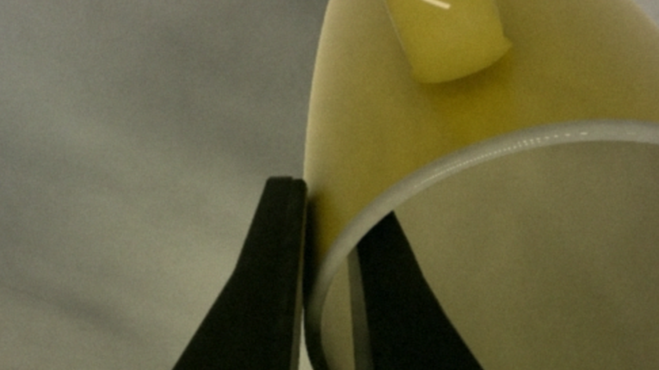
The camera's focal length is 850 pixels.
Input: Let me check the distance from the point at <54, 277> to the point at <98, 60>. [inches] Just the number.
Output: 4.5
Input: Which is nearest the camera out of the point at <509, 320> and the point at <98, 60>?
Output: point at <509, 320>
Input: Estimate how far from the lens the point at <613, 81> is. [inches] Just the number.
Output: 4.9
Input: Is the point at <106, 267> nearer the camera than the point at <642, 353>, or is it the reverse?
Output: point at <642, 353>
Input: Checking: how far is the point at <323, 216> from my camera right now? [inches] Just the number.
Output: 5.4
